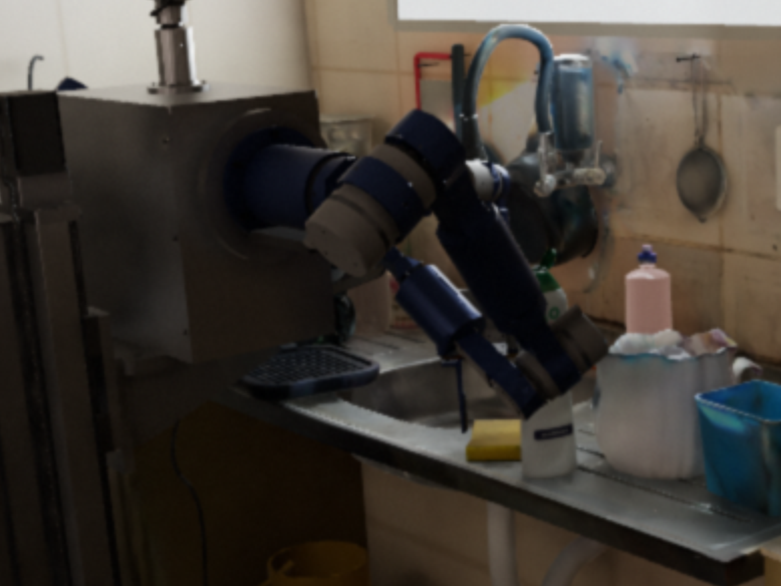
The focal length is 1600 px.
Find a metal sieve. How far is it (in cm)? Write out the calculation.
Location: (709, 195)
Endpoints: (701, 146), (701, 216)
Span in pixels = 216 - 146 = 70 px
True span ≈ 9.9 cm
Depth = focal length × true span / span in pixels = 1600 × 9.9 / 70 = 226.3 cm
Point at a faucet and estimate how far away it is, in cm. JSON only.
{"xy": [470, 137], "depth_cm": 219.6}
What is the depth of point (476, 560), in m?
2.934
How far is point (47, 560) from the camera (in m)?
1.709
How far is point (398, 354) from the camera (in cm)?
258.2
